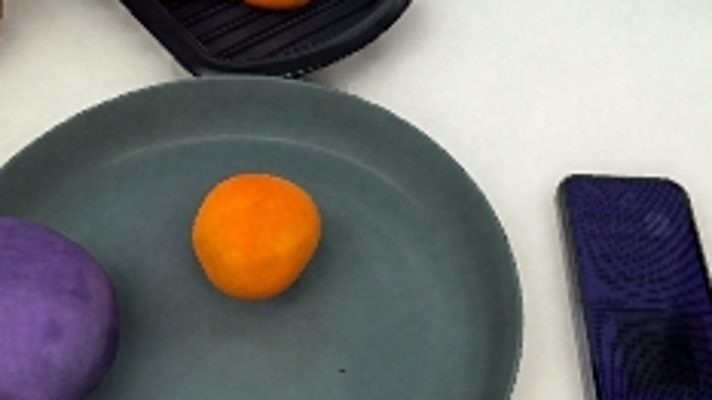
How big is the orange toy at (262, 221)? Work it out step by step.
Actual size ≈ 5.7 cm
Edge pixels: (219, 286), (290, 181)
Size in pixels = sqrt((290 - 219)^2 + (286 - 181)^2) = 127 px
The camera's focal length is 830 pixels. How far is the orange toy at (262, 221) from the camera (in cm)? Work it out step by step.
Depth = focal length * actual size / size in pixels = 830 * 5.7 / 127 = 37.3 cm
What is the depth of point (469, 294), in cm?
39.3
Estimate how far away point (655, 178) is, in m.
0.44
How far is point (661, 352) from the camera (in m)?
0.38
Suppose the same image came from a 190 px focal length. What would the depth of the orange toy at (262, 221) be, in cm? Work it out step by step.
Depth = focal length * actual size / size in pixels = 190 * 5.7 / 127 = 8.5 cm
